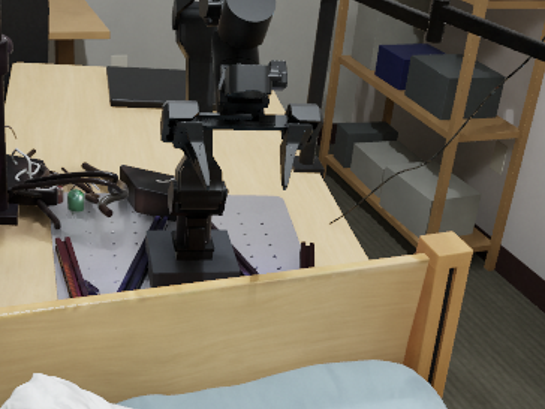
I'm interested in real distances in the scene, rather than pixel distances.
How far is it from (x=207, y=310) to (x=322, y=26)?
83.3 centimetres

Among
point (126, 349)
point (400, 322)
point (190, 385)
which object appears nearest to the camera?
point (126, 349)

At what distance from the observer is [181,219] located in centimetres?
137.2

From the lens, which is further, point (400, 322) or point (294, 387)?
point (400, 322)

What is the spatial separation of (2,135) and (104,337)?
1.848 ft

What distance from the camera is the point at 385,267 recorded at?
121.8cm

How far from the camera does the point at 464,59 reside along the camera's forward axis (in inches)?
109.27

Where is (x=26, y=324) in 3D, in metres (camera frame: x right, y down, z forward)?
(-0.298, 0.145, 1.035)

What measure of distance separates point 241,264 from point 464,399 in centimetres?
133.6

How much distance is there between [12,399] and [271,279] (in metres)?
0.378

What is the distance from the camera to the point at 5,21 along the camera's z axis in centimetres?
231.0

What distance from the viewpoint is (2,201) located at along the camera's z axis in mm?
1556

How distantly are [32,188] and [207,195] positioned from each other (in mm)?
375

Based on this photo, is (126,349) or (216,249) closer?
(126,349)

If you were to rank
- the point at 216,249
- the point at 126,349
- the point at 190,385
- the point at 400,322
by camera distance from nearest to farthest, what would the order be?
the point at 126,349
the point at 190,385
the point at 400,322
the point at 216,249

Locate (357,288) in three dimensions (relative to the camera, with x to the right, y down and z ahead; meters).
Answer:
(0.122, 0.121, 1.218)

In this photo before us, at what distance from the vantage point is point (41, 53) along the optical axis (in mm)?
2416

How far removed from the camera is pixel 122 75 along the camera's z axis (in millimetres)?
2246

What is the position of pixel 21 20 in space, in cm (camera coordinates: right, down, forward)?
(-67.4, -49.5, 233.2)

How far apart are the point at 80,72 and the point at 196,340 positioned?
1.322 m

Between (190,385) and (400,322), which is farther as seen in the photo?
(400,322)

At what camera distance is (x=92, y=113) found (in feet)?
6.738

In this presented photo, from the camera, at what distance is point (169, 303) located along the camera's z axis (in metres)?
1.102
